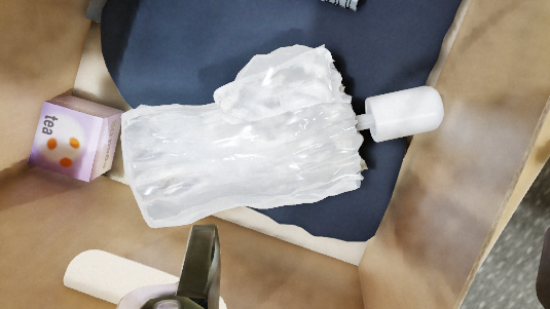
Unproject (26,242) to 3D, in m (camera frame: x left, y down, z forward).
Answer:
(0.165, 0.059, 0.398)

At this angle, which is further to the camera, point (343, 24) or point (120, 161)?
point (120, 161)

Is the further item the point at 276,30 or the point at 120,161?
the point at 120,161

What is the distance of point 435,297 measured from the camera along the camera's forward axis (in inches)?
13.09

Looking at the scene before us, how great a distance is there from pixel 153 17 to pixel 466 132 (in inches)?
10.46

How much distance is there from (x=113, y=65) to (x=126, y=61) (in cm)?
1.3

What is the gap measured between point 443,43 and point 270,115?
0.598 feet

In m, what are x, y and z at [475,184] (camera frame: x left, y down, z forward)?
(-0.113, 0.017, 0.338)

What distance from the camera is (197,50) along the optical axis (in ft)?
1.633

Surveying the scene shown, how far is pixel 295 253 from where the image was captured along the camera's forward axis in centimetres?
54.5

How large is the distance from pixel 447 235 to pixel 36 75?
328 millimetres

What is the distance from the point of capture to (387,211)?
20.85 inches

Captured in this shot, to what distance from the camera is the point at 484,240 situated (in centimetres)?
29.3

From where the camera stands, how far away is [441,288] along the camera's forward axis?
1.076 ft

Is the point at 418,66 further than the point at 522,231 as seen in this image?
No

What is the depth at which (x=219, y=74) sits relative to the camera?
500mm

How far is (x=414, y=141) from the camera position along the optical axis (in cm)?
52.7
